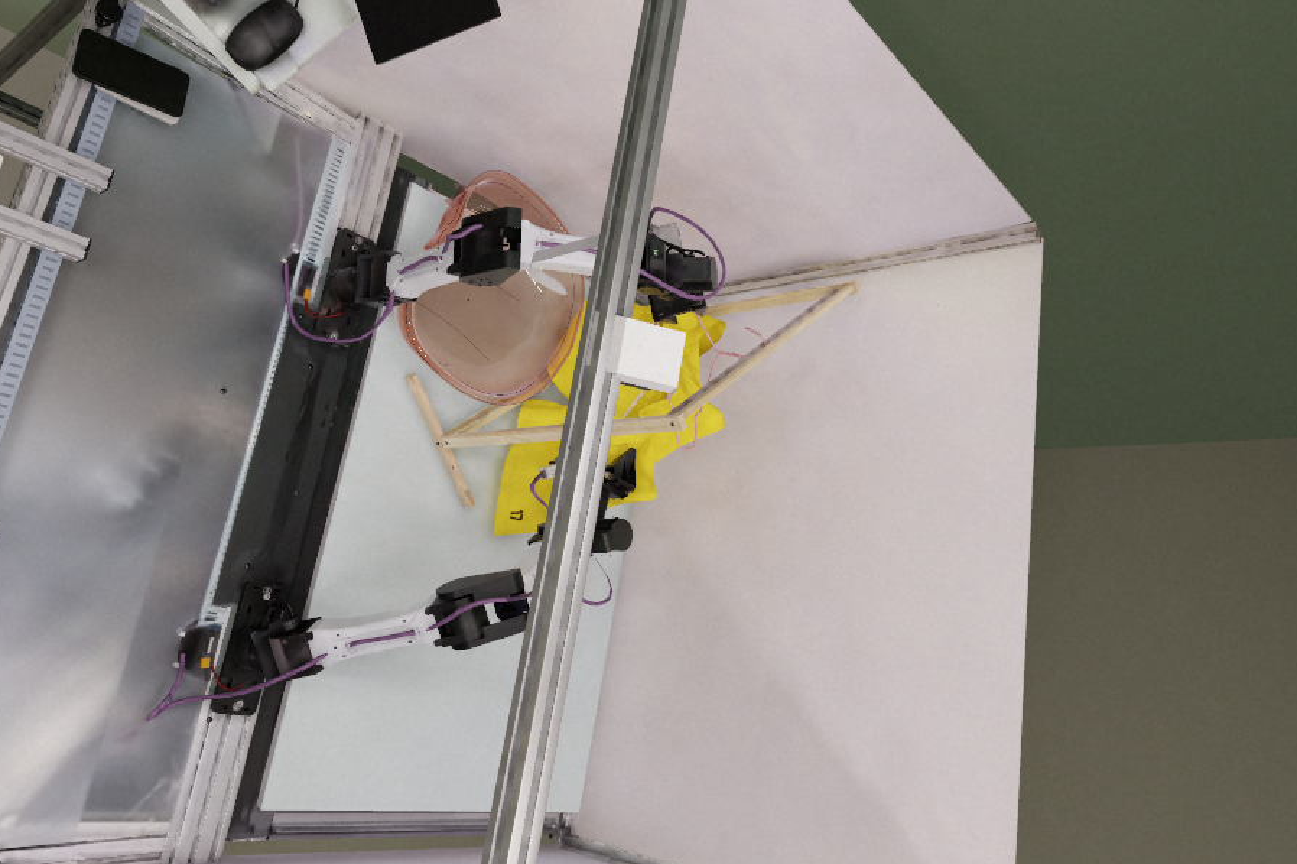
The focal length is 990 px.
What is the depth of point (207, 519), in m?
1.515
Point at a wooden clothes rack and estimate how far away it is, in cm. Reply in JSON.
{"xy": [660, 424], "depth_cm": 147.8}
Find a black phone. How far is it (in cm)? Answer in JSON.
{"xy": [98, 65], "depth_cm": 140.2}
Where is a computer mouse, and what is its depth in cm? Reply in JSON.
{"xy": [252, 51], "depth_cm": 125.1}
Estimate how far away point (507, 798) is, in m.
0.751
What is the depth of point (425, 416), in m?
1.816
